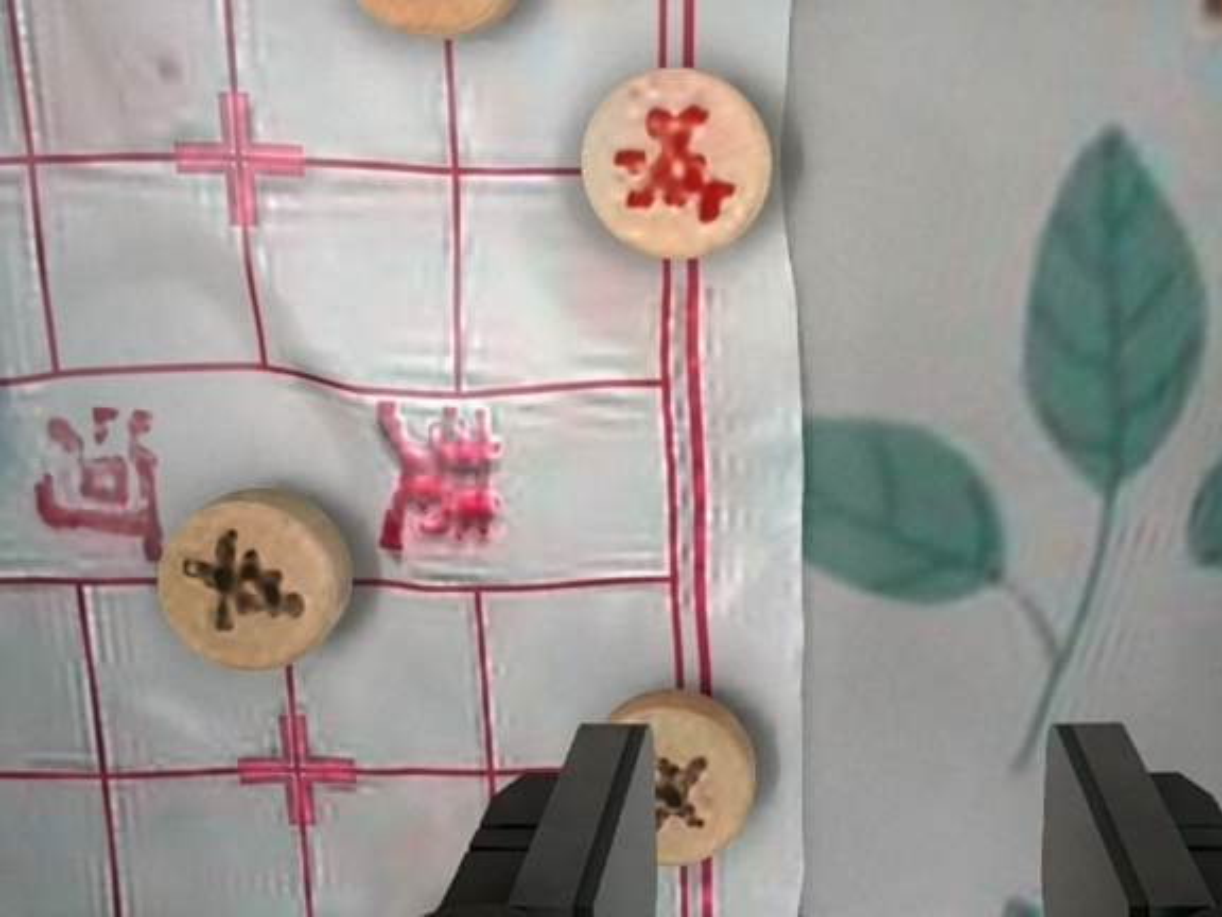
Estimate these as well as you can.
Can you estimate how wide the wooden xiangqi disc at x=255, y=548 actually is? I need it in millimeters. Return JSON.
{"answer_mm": 26}
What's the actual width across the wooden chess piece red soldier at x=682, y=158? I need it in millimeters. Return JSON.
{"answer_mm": 25}
